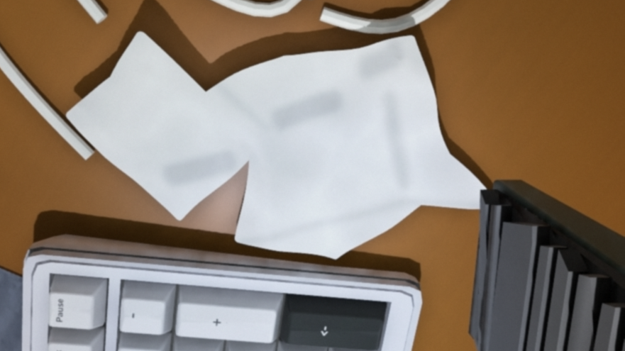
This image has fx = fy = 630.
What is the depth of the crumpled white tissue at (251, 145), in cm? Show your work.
Actual span ≈ 12.5 cm
Edges: (90, 143), (446, 148)
Span in the image = √((446 - 90)² + (148 - 143)²) = 356 px
Distance = focal length × actual span / span in the image = 630 × 12.5 / 356 = 22.1 cm
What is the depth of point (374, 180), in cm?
23.6
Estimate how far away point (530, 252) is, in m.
0.07
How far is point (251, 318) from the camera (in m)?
0.22
